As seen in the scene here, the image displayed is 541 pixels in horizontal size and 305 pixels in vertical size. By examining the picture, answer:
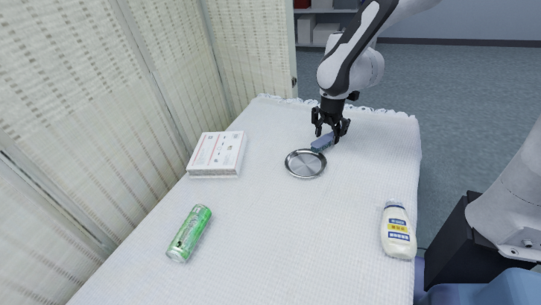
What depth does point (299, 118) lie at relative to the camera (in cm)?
103.8

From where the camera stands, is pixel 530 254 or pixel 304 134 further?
pixel 304 134

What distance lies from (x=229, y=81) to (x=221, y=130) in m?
0.283

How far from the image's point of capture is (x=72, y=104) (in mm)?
633

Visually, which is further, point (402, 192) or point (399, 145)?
point (399, 145)

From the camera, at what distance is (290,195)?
740 mm

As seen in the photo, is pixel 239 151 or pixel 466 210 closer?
pixel 466 210

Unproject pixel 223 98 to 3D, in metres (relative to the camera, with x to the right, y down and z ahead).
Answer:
(-0.274, -0.311, 1.431)

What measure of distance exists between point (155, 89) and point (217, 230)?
0.565 meters

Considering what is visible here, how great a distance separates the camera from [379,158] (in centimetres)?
82.0

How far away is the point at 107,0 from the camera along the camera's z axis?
69.9 cm

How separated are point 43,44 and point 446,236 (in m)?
1.162

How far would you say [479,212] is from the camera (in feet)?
1.941

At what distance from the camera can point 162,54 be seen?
92.5 centimetres

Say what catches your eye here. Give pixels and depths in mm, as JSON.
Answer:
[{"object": "green can", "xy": [188, 241], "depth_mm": 606}, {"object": "grey brush", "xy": [319, 143], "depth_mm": 842}, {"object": "round silver container", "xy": [301, 163], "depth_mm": 835}, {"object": "cream mayonnaise bottle", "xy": [394, 233], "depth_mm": 571}]

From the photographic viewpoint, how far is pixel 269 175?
811 millimetres

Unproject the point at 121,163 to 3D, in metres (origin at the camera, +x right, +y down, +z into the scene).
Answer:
(-0.475, 0.036, 0.790)

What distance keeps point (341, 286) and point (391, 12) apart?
56.1cm
